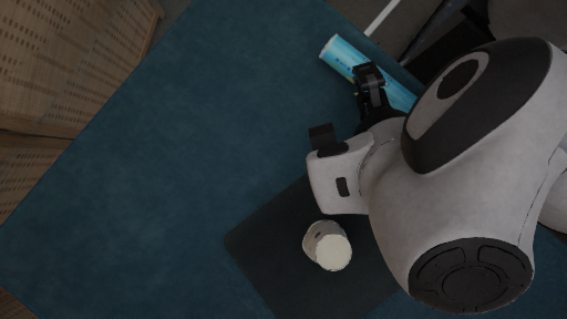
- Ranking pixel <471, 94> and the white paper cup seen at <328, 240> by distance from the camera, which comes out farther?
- The white paper cup seen at <328, 240>.
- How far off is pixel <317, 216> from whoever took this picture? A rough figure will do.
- 64 centimeters.
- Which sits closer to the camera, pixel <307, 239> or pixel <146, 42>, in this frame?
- Pixel <307, 239>.
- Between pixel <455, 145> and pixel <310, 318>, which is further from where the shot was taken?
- Pixel <310, 318>.
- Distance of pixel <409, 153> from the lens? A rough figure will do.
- 27 centimeters.
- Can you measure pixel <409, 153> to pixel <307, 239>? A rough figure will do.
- 38 centimeters.
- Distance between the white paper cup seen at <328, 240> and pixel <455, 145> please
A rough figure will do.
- 35 centimeters.
